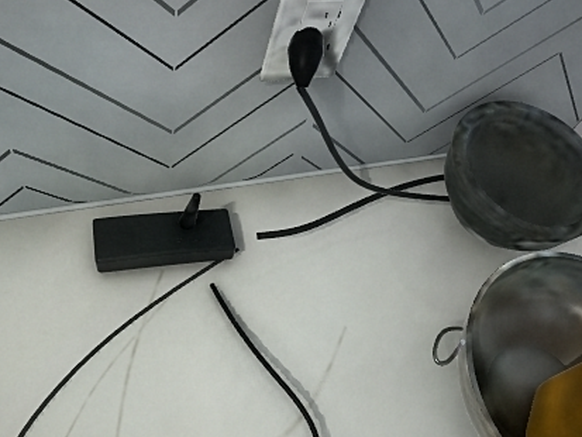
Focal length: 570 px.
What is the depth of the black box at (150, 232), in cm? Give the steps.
Real size ≈ 14.5 cm
Opposite edges: (93, 239), (230, 224)
Size in pixels = √((230 - 93)² + (239 - 224)²) = 138 px
Distance from the camera = focal length × real size / size in pixels = 570 × 14.5 / 138 = 59.9 cm
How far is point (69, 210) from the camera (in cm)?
63.4
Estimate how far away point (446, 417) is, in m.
0.624
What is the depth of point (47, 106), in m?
0.498
